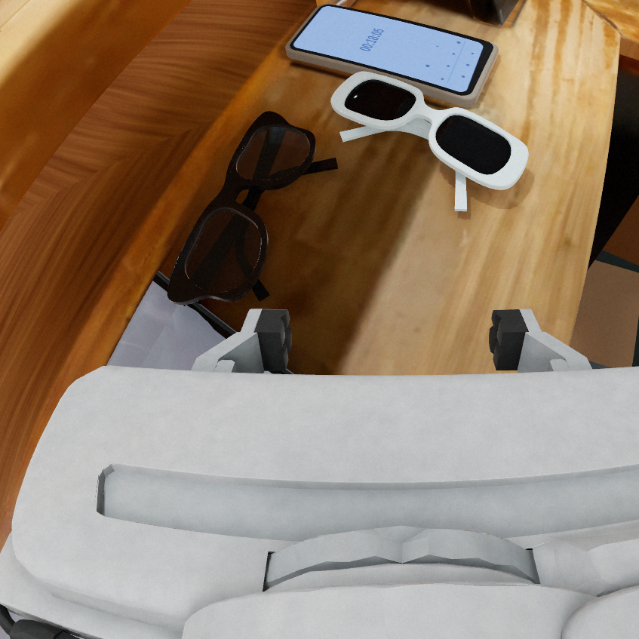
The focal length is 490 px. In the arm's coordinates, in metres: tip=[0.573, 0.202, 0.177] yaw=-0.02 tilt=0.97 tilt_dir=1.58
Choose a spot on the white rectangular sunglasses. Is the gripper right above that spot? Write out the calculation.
White rectangular sunglasses: pixel (470, 142)
Where the gripper would land: (396, 388)
Gap right in the image ~ 0.056 m
Gap up in the image ~ 0.163 m
Image right, in the arm's axes = (cos(yaw), sin(yaw)) = (cos(-0.02), sin(-0.02)) = (1.000, -0.020)
Image up, in the arm's axes = (-sin(yaw), cos(yaw)) = (0.020, 1.000)
Move = gap right * image right + gap up * image up = 0.056 * (1.000, -0.020) + 0.163 * (0.020, 1.000) = (0.059, 0.162) m
Goal = tip + move = (0.573, 0.202) + (0.059, 0.162) = (0.632, 0.364) m
Length of the move = sqrt(0.059**2 + 0.162**2) = 0.172 m
Lined up (within 0.02 m)? 0.172 >= 0.02, so no
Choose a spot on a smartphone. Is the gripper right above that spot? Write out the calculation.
Smartphone: pixel (432, 71)
Where the gripper would land: (396, 388)
Gap right in the image ~ 0.037 m
Gap up in the image ~ 0.263 m
Image right, in the arm's axes = (cos(yaw), sin(yaw)) = (cos(-0.02), sin(-0.02)) = (1.000, -0.020)
Image up, in the arm's axes = (-sin(yaw), cos(yaw)) = (0.020, 1.000)
Move = gap right * image right + gap up * image up = 0.037 * (1.000, -0.020) + 0.263 * (0.020, 1.000) = (0.042, 0.262) m
Goal = tip + move = (0.573, 0.202) + (0.042, 0.262) = (0.615, 0.464) m
Length of the move = sqrt(0.042**2 + 0.262**2) = 0.265 m
Lined up (within 0.02 m)? 0.265 >= 0.02, so no
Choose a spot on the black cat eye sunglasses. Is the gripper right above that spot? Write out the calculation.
Black cat eye sunglasses: pixel (276, 158)
Where the gripper would land: (396, 388)
Gap right in the image ~ -0.081 m
Gap up in the image ~ 0.154 m
Image right, in the arm's axes = (cos(yaw), sin(yaw)) = (cos(-0.02), sin(-0.02)) = (1.000, -0.020)
Image up, in the arm's axes = (-sin(yaw), cos(yaw)) = (0.020, 1.000)
Move = gap right * image right + gap up * image up = -0.081 * (1.000, -0.020) + 0.154 * (0.020, 1.000) = (-0.078, 0.156) m
Goal = tip + move = (0.573, 0.202) + (-0.078, 0.156) = (0.495, 0.358) m
Length of the move = sqrt((-0.078)**2 + 0.156**2) = 0.174 m
Lined up (within 0.02 m)? 0.174 >= 0.02, so no
